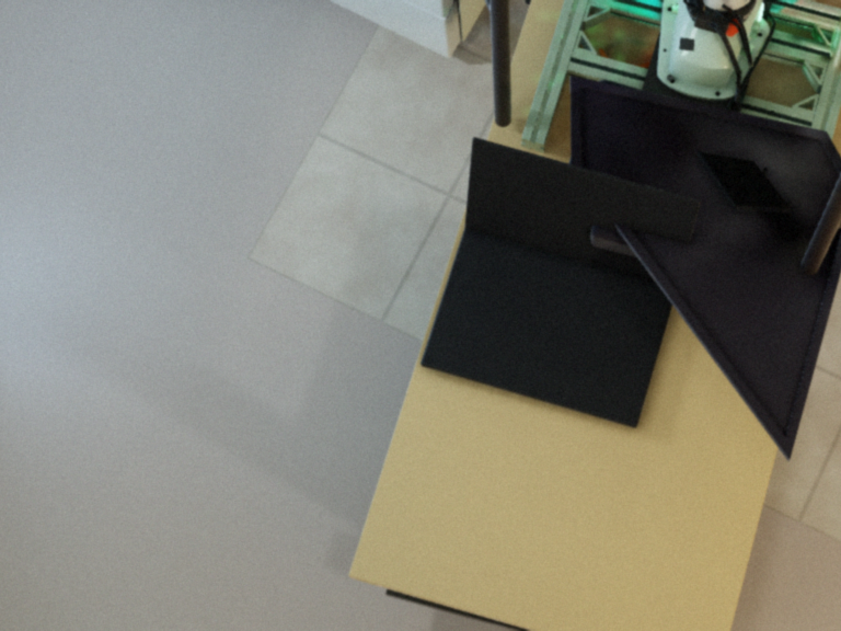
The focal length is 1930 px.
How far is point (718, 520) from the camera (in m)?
3.119
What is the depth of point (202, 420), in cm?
388.9
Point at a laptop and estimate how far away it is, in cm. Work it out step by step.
Position in the image: (534, 222)
Opposite edges: (523, 396), (587, 168)
Size in pixels = √((587 - 523)² + (396 - 168)²) = 237 px
True size ≈ 40.0 cm
Distance from the camera = focal length · true size / size in pixels = 1930 · 40.0 / 237 = 325.7 cm
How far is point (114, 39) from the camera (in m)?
4.119
